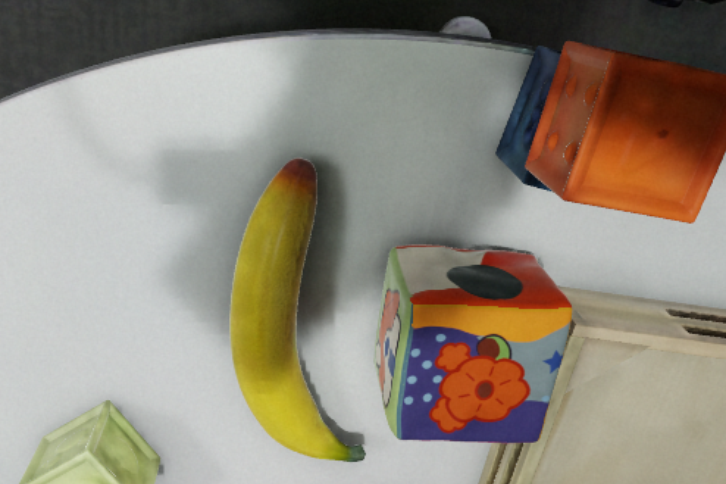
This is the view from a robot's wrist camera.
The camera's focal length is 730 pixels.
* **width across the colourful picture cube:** 96 millimetres.
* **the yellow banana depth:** 405 millimetres.
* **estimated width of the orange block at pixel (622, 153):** 73 millimetres.
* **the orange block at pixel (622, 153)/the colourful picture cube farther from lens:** The colourful picture cube.
